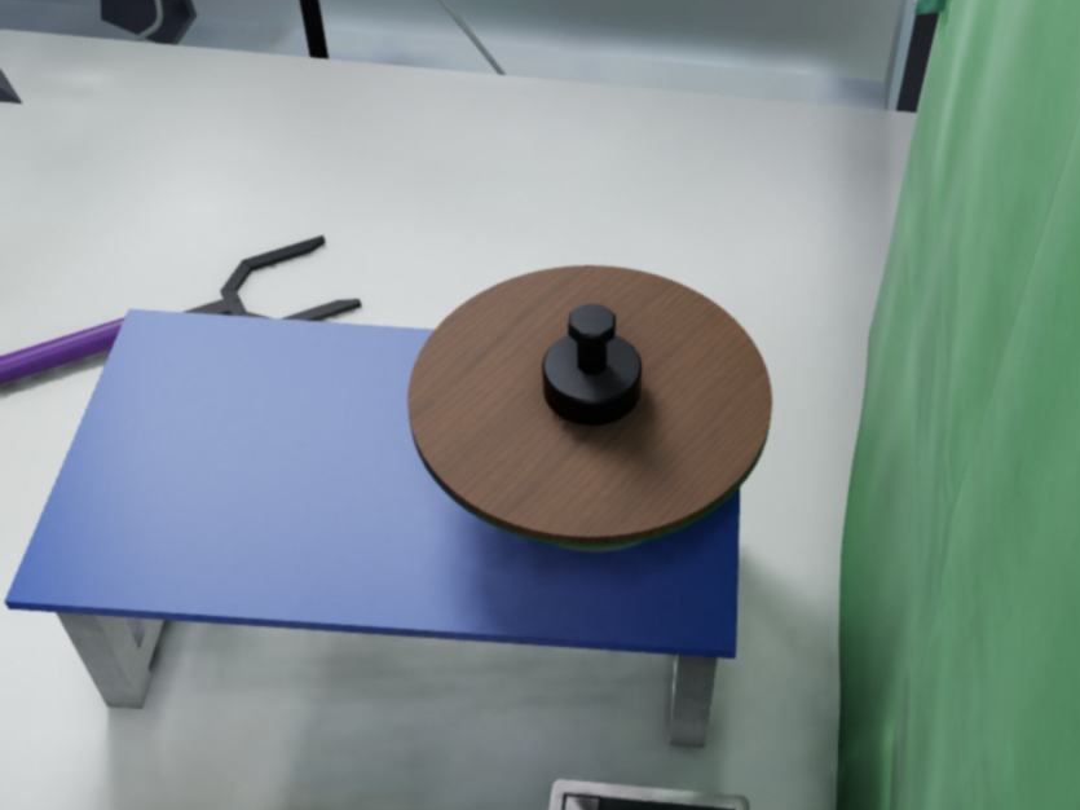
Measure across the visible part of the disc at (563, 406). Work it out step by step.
Physical size ~ 15.5 cm
Edge pixels: (407, 406), (772, 406)
Size in the image = 772 - 407 = 365 px
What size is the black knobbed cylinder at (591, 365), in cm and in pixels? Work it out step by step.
Physical size ~ 5.1 cm
Edge pixels: (591, 304), (591, 425)
Size in the image = 425 - 304 = 121 px
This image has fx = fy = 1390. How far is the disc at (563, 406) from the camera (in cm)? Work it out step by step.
Depth = focal length * physical size / size in the image = 1390 * 15.5 / 365 = 59.0 cm
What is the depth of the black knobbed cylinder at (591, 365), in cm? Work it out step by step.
Depth = focal length * physical size / size in the image = 1390 * 5.1 / 121 = 58.6 cm
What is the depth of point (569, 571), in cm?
60.7
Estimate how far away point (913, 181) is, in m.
0.726
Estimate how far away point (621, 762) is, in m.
0.682
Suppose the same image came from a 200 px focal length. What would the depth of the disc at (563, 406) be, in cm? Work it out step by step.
Depth = focal length * physical size / size in the image = 200 * 15.5 / 365 = 8.5 cm
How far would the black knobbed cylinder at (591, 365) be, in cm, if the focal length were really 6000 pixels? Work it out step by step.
Depth = focal length * physical size / size in the image = 6000 * 5.1 / 121 = 252.9 cm
